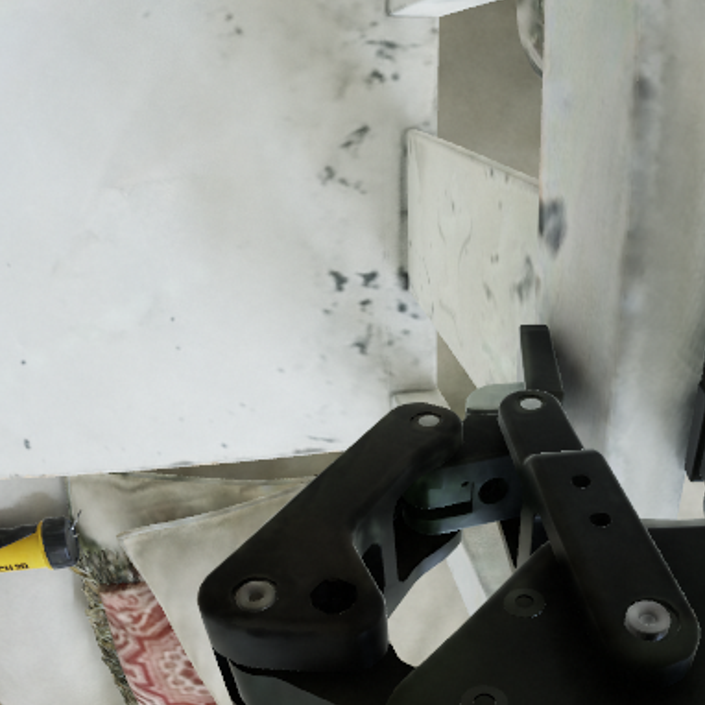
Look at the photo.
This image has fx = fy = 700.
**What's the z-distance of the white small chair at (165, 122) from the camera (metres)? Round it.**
Around 0.32 metres.

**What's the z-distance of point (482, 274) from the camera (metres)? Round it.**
Its depth is about 0.23 metres.

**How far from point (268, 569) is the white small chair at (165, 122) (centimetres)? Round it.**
Estimated: 28 centimetres.

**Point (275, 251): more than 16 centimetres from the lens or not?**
Yes

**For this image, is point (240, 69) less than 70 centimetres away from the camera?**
Yes

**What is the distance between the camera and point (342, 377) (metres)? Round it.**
Its depth is about 0.38 metres.

